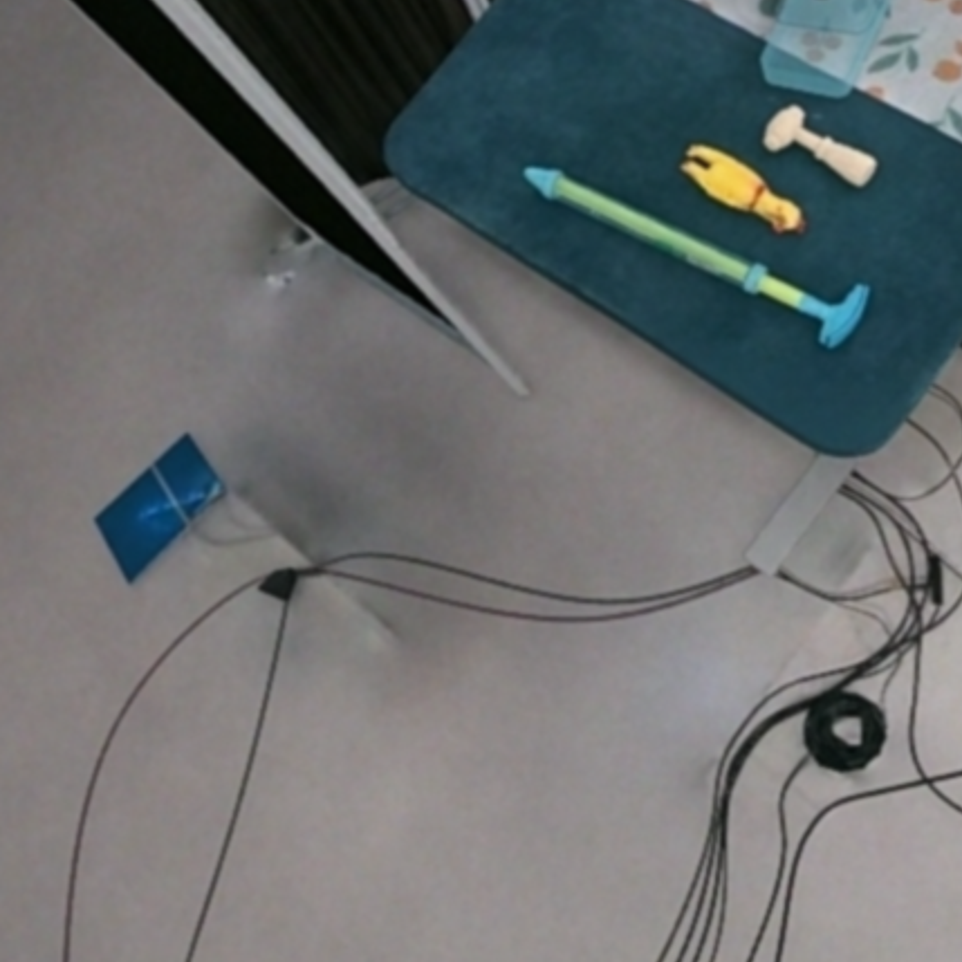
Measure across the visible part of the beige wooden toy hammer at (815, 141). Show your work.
True size ≈ 12.0 cm
Opposite edges: (771, 123), (875, 165)
Size in pixels = √((875 - 771)² + (165 - 123)²) = 112 px
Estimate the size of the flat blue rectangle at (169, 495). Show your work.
True size ≈ 26.5 cm
Opposite edges: (112, 553), (206, 459)
Size in pixels = √((206 - 112)² + (553 - 459)²) = 133 px
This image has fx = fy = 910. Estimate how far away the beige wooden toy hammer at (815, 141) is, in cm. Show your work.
Depth = focal length × true size / size in pixels = 910 × 12.0 / 112 = 97.5 cm
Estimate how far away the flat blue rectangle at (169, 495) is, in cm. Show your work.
Depth = focal length × true size / size in pixels = 910 × 26.5 / 133 = 181.3 cm
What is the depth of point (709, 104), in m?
1.046
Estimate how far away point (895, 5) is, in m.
1.026
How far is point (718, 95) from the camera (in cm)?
104.7
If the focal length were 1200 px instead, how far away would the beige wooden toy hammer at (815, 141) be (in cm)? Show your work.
Depth = focal length × true size / size in pixels = 1200 × 12.0 / 112 = 128.6 cm
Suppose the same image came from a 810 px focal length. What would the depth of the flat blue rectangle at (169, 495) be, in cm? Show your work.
Depth = focal length × true size / size in pixels = 810 × 26.5 / 133 = 161.4 cm
